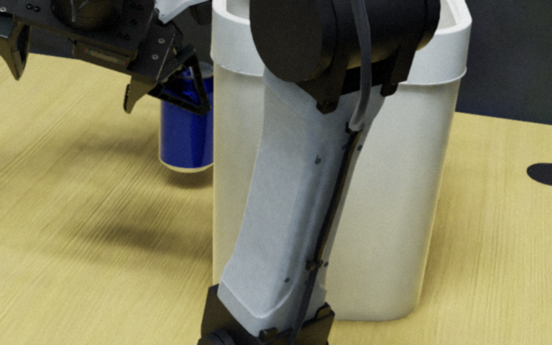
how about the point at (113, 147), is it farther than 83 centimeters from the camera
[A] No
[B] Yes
B
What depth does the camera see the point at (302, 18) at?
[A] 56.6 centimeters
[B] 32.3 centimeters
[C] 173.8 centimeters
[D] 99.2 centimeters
A
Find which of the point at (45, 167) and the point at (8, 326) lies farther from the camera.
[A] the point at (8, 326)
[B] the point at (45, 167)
B
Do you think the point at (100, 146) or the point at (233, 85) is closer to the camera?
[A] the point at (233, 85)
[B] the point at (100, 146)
A
